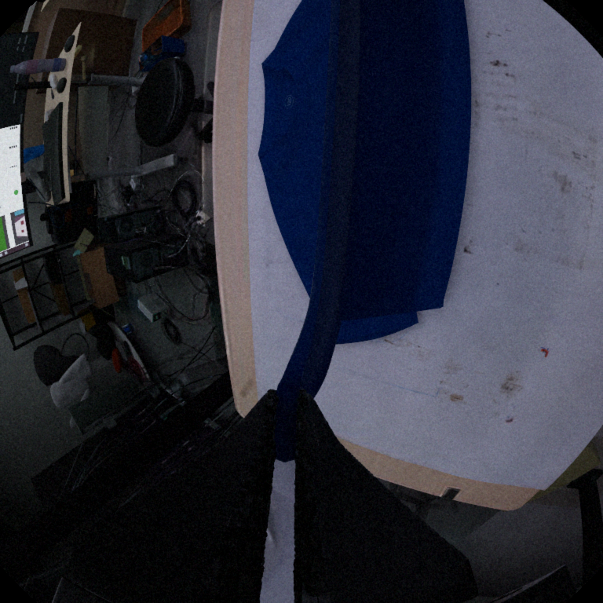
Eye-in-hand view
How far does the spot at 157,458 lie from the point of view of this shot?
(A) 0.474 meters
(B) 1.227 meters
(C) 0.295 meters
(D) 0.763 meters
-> D
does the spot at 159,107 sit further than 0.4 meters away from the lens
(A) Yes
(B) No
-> A
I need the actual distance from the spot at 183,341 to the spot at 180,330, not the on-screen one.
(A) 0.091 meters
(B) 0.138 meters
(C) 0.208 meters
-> A
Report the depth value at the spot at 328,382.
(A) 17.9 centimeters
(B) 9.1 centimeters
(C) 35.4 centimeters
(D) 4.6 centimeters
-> C
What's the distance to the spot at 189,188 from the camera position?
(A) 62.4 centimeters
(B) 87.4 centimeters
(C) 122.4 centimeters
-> C
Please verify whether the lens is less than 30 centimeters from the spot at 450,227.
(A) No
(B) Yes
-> B
